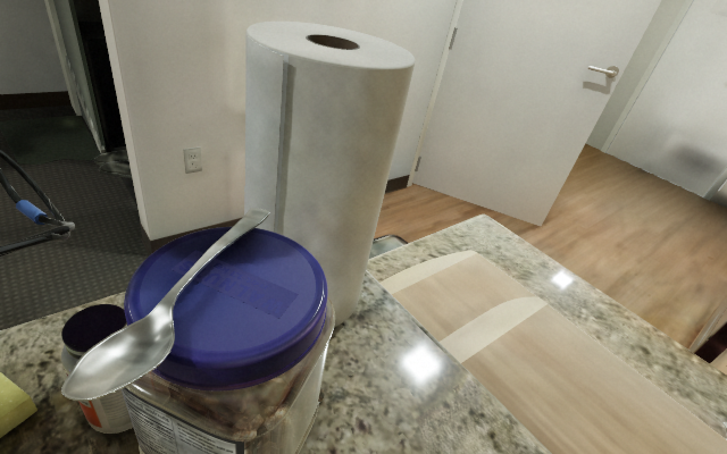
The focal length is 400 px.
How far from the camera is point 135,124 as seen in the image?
146.2 centimetres

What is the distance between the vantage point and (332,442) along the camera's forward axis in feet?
1.132

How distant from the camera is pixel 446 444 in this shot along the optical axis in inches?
14.19

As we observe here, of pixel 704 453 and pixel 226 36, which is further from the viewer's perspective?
pixel 226 36

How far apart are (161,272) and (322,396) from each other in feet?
0.604

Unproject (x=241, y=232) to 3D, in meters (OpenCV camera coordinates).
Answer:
(-0.082, 0.003, 0.271)

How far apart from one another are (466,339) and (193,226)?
1.595 m

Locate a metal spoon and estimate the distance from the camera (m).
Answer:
[119, 355], 0.187 m

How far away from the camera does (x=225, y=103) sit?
5.343 ft

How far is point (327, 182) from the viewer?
1.059 ft

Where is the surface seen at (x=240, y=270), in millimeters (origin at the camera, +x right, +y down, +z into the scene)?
(-76, 27, 248)

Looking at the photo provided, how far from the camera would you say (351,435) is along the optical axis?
352 mm

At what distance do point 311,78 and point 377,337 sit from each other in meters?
0.285

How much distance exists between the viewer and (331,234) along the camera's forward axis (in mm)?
356

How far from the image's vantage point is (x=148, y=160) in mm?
1563

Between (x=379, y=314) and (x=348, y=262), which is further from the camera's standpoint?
(x=379, y=314)

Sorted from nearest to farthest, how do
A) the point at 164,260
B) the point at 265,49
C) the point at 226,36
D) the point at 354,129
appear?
1. the point at 164,260
2. the point at 265,49
3. the point at 354,129
4. the point at 226,36

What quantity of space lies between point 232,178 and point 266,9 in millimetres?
724
